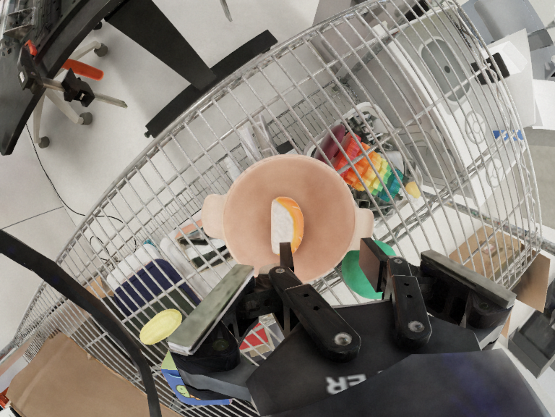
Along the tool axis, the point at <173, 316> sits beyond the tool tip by 74 mm.
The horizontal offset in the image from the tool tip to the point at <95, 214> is 290 mm left.
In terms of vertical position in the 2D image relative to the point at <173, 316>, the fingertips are further up.
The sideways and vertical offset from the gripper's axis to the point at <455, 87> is 200 mm right and 166 mm up.
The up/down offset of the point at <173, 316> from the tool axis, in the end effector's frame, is 129 mm down.
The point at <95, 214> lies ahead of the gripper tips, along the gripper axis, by 113 mm.
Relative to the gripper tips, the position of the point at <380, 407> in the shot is lower.
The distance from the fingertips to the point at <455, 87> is 283 mm.
